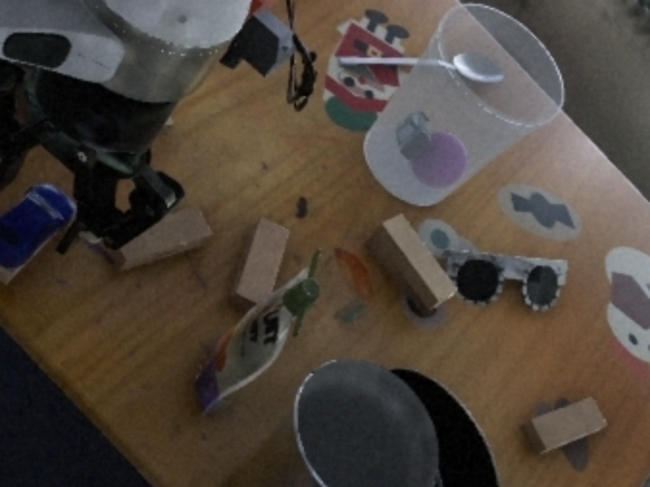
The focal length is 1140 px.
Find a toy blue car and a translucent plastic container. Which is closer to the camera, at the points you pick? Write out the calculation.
Toy blue car: pixel (12, 237), depth ≈ 70.8 cm
Translucent plastic container: pixel (512, 87), depth ≈ 93.1 cm
Comparison: 70.8 < 93.1
Answer: toy blue car
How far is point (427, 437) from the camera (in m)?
0.675
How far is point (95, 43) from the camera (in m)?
0.547
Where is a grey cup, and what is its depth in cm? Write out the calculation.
Location: (385, 459)
Opposite edges: (233, 485), (428, 415)
Size in pixels = √((428 − 233)² + (485 − 415)²) = 207 px
Physical size ≈ 13.3 cm
Distance from the camera = focal length × physical size / size in pixels = 1140 × 13.3 / 207 = 73.2 cm
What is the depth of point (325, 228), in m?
0.889
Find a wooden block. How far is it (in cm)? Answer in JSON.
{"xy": [581, 420], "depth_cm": 89.0}
